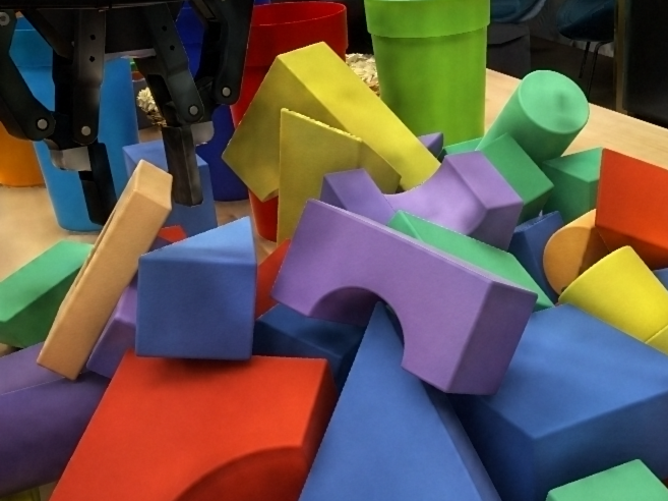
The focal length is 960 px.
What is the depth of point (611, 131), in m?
0.84
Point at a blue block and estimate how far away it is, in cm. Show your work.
Location: (175, 297)
Edges: (137, 284), (256, 288)
Size in the image = sqrt((256 - 137)**2 + (288 - 284)**2) = 119 px
Actual size ~ 3.8 cm
Depth = focal length * actual size / size in the image = 960 * 3.8 / 119 = 30.7 cm
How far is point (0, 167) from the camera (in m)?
0.81
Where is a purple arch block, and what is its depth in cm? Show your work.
Location: (432, 299)
Edges: (286, 251), (514, 352)
Size in the image = sqrt((514 - 286)**2 + (352 - 251)**2) = 249 px
Actual size ~ 8.2 cm
Depth = focal length * actual size / size in the image = 960 * 8.2 / 249 = 31.6 cm
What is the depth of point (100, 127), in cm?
66.7
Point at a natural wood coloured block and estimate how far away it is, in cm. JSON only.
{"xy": [87, 324], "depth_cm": 34.9}
